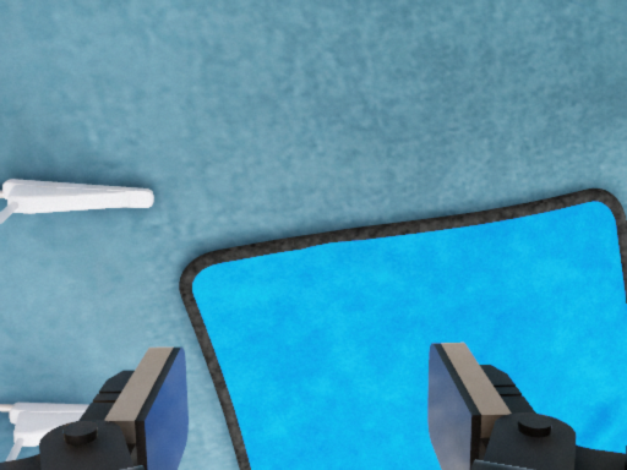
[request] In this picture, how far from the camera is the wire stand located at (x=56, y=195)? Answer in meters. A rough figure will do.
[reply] 0.39 m
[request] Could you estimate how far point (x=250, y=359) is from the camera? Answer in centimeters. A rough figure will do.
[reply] 45 cm
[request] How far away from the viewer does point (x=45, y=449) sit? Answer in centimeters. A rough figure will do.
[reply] 11 cm
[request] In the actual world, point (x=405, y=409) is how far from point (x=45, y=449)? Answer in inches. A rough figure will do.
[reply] 15 in
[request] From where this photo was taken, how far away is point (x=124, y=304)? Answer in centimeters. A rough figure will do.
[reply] 44 cm
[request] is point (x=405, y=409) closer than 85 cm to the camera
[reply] yes
